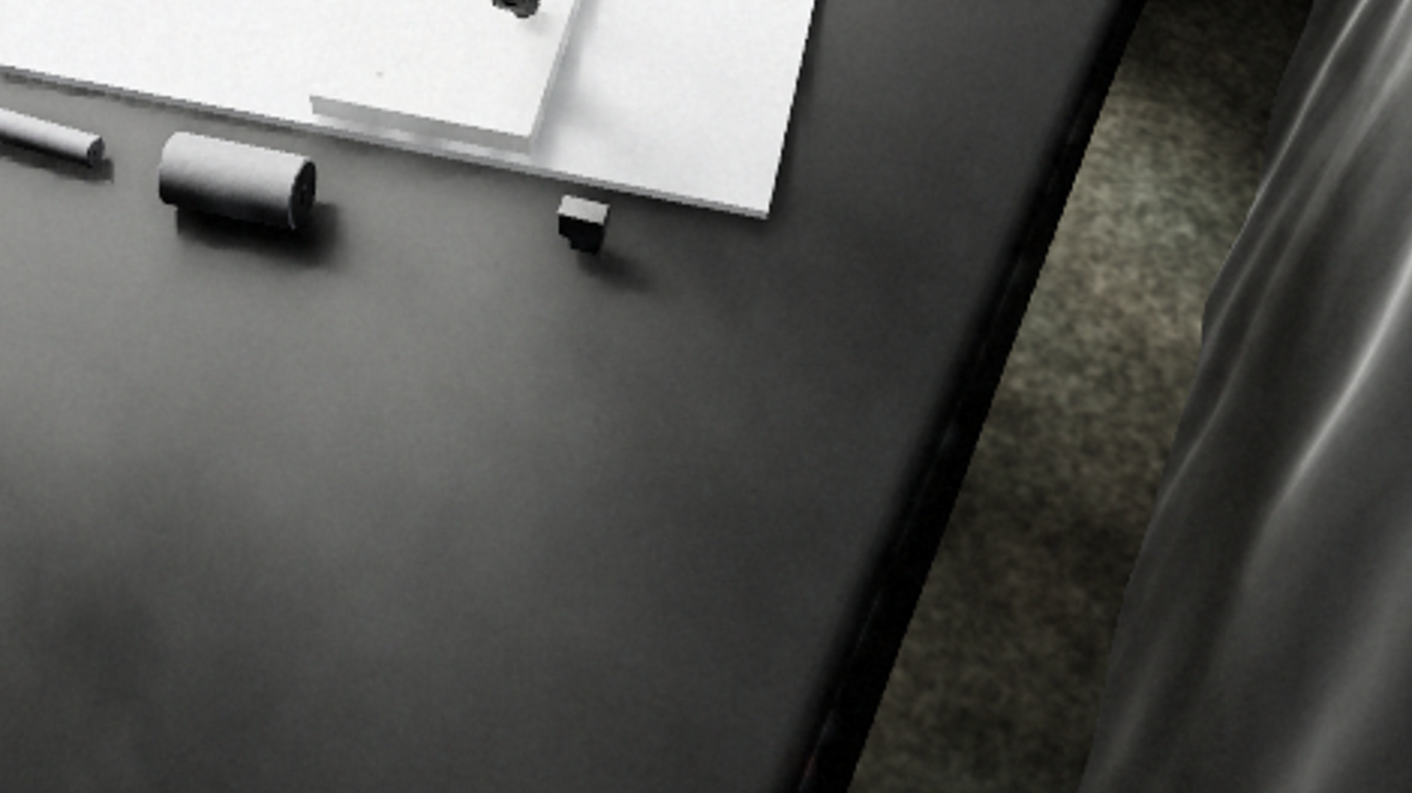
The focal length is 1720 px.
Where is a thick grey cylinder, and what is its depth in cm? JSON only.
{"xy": [193, 172], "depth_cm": 74.7}
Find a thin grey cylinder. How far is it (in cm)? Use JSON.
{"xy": [58, 136], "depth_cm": 76.9}
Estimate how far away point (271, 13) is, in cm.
83.3
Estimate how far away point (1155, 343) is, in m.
1.701
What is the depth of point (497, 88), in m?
0.804
